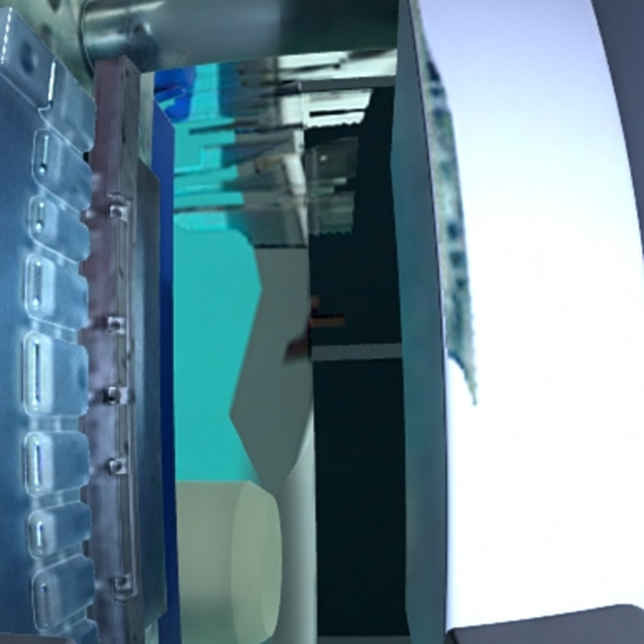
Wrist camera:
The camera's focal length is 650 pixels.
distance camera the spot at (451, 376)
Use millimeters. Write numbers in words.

one hundred ten millimetres

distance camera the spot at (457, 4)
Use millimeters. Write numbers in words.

one hundred twenty millimetres

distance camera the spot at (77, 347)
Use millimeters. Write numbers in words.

one hundred sixty-four millimetres

